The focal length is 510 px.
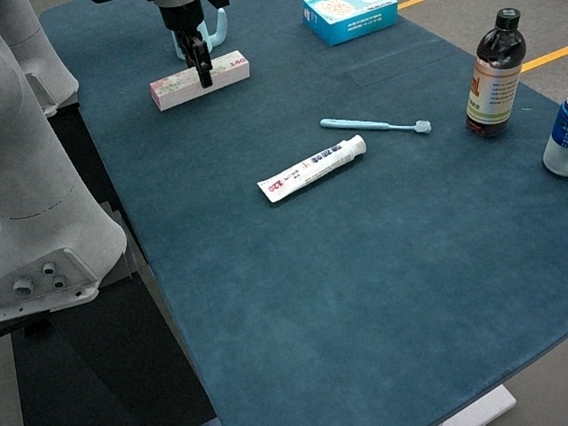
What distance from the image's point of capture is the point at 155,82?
3.340ft

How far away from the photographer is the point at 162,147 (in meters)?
0.925

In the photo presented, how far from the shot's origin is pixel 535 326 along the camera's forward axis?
0.600 meters

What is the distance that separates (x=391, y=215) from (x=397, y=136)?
18.0cm

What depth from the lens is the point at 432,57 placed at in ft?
3.316

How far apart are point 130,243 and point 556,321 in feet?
1.954

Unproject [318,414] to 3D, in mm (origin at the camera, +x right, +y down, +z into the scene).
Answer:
(38, 221, 563)

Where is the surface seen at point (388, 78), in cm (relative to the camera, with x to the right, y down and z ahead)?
(19.9, -25.7, 98.1)

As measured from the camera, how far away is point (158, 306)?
32.36 inches

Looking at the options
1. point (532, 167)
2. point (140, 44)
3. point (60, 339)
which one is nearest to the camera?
point (532, 167)

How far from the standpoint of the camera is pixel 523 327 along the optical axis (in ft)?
1.972

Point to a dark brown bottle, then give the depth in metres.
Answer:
(501, 68), 0.741 metres

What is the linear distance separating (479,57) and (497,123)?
0.384ft

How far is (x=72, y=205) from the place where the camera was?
0.656m

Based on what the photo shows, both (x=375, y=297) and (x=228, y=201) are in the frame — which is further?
(x=228, y=201)

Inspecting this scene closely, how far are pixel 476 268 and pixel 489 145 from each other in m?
0.250

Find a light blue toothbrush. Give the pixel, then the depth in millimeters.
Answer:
(340, 123), 891 millimeters

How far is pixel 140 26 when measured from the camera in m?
1.272

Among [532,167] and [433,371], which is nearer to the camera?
[433,371]

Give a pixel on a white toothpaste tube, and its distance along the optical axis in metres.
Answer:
(273,185), 0.802 metres
